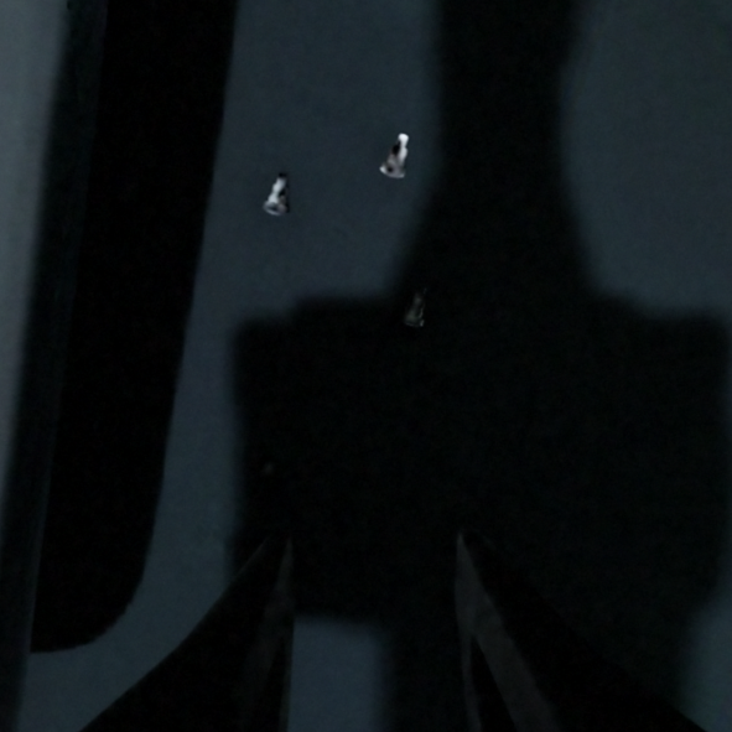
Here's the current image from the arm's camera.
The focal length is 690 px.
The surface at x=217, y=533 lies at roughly 16.0 centimetres from the camera.
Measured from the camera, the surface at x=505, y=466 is 15.6 centimetres away.
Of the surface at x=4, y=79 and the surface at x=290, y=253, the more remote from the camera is the surface at x=290, y=253.
